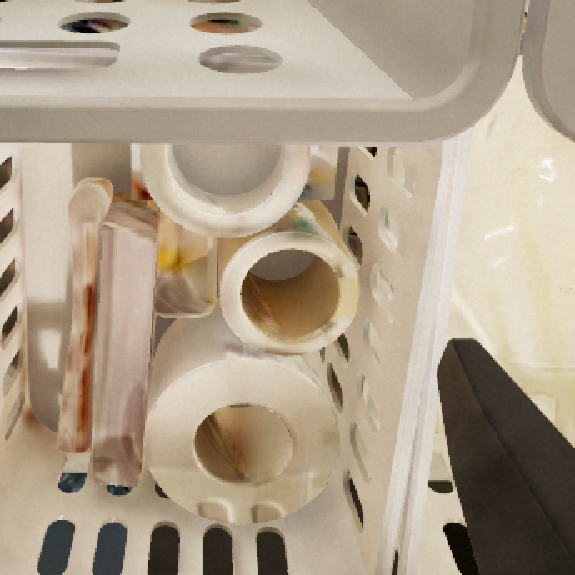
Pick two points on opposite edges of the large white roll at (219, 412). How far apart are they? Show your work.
Actual span ≈ 6.3 cm
Opposite edges: (151, 377), (333, 472)
Apparent span = √((333 - 151)² + (472 - 377)²) = 205 px
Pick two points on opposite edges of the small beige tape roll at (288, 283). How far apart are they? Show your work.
Actual span ≈ 3.9 cm
Opposite edges: (223, 315), (349, 255)
Apparent span = √((349 - 223)² + (315 - 255)²) = 140 px
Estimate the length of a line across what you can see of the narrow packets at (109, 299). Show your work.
Actual span ≈ 9.4 cm
Opposite edges: (101, 482), (115, 193)
Apparent span = √((115 - 101)² + (482 - 193)²) = 289 px
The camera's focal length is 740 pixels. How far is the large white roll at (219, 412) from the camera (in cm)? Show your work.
Depth = focal length × actual span / apparent span = 740 × 6.3 / 205 = 22.7 cm
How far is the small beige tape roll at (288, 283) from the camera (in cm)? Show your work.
Depth = focal length × actual span / apparent span = 740 × 3.9 / 140 = 20.6 cm
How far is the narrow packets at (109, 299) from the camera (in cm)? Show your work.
Depth = focal length × actual span / apparent span = 740 × 9.4 / 289 = 24.1 cm
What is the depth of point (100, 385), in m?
0.229
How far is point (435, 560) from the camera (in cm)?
22.0
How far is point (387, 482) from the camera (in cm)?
19.0
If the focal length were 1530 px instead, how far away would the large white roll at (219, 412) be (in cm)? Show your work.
Depth = focal length × actual span / apparent span = 1530 × 6.3 / 205 = 47.0 cm
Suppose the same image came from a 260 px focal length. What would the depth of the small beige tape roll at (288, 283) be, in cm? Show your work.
Depth = focal length × actual span / apparent span = 260 × 3.9 / 140 = 7.2 cm
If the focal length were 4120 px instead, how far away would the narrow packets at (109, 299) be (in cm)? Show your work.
Depth = focal length × actual span / apparent span = 4120 × 9.4 / 289 = 134.0 cm
